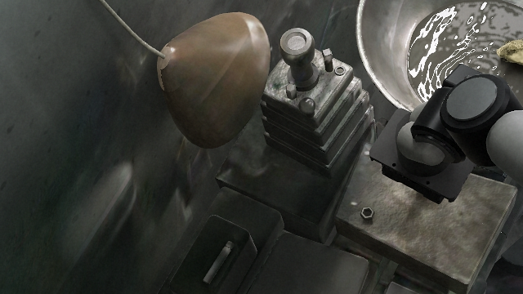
Operator: For my lab report, what is the width of the brown lamp shade located at (215, 89)?
Robot: 124 mm
Operator: When you look at this picture and think about how far things are from the camera, which would you say is nearer, the brown lamp shade located at (215, 89) or the yellow bristled brush?
Robot: the brown lamp shade
Operator: Give me the depth of the long thin cord.
Robot: 802 mm
